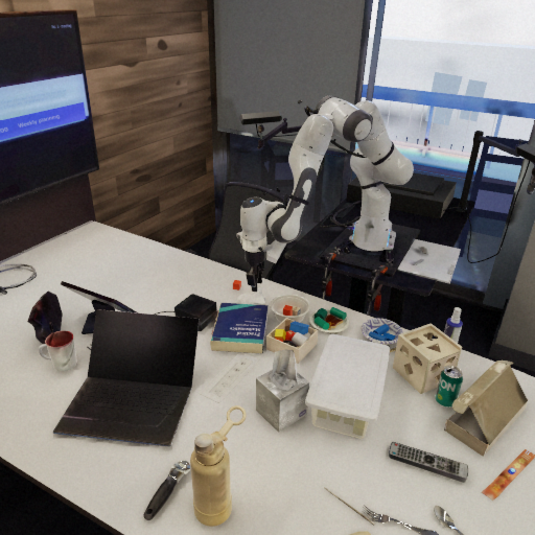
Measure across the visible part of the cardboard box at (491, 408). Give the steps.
True size ~ 17.3 cm
Opposite edges: (468, 387), (510, 425)
Size in the image = sqrt((510 - 468)**2 + (425 - 387)**2) = 57 px
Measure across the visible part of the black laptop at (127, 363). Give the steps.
True size ~ 40.6 cm
Opposite edges: (119, 440), (133, 312)
Size in the image = sqrt((133 - 119)**2 + (440 - 312)**2) = 129 px
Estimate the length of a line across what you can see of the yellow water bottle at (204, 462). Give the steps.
True size ~ 9.0 cm
Opposite edges: (190, 460), (229, 467)
Size in the image = sqrt((229 - 190)**2 + (467 - 460)**2) = 40 px
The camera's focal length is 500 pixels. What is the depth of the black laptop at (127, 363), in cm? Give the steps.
Depth = focal length * true size / size in the image = 500 * 40.6 / 129 = 157.4 cm
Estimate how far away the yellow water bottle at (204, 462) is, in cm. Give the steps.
Depth = focal length * true size / size in the image = 500 * 9.0 / 40 = 112.5 cm
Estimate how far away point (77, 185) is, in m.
2.503
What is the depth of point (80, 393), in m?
1.531
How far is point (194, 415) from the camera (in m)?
1.481
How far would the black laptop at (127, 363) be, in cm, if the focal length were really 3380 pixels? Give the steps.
Depth = focal length * true size / size in the image = 3380 * 40.6 / 129 = 1063.8 cm
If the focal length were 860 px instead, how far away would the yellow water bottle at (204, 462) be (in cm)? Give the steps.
Depth = focal length * true size / size in the image = 860 * 9.0 / 40 = 193.5 cm
